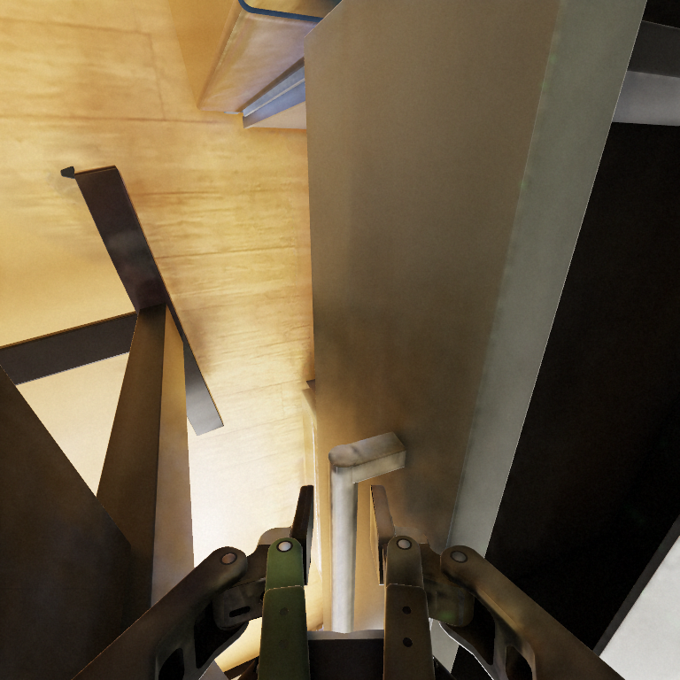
Q1. How big is the depth gap between the surface at 71,522 and the surface at 410,604? Roughly is fine. Tell me briefly.
A1. Something like 0.11m.

Q2. Would the surface at 68,151 be more than 0.4m from the camera in this shot?
A2. yes

Q3. nearer the camera? the surface at 521,266 or the surface at 420,416
Tell me briefly.
A3. The surface at 521,266 is nearer the lens.

Q4. Does the gap between the lens and the surface at 564,563 exceed 0.3m?
A4. yes

Q5. Distance from camera to the surface at 197,633: does it exceed 0.05m?
A5. yes

